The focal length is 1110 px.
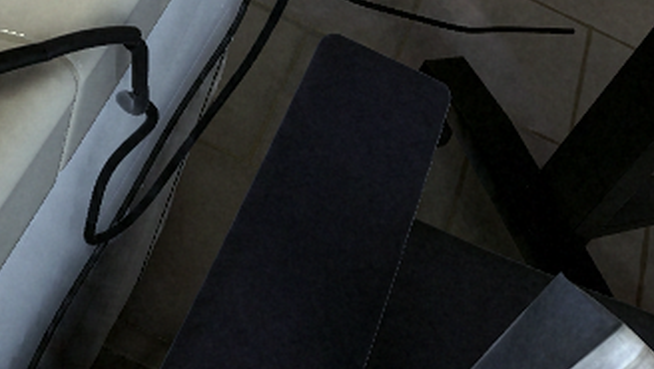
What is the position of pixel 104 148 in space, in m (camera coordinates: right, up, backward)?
(-0.123, 0.020, -0.619)

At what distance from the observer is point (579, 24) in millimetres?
1966

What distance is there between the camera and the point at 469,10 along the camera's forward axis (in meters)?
1.892

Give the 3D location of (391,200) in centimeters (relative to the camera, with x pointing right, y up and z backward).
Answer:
(4.4, -1.1, -75.8)

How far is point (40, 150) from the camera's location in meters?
0.346

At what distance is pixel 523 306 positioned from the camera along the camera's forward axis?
1010mm

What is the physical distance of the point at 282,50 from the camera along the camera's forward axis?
1.699 meters

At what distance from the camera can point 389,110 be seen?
2.661ft

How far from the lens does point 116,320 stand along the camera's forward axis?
1350 mm

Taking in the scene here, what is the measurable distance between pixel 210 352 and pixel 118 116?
0.475 feet

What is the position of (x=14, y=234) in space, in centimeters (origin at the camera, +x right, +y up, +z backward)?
(-10.2, -1.6, -36.8)

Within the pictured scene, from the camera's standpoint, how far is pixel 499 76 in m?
1.822

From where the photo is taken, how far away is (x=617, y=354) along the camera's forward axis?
0.464 m
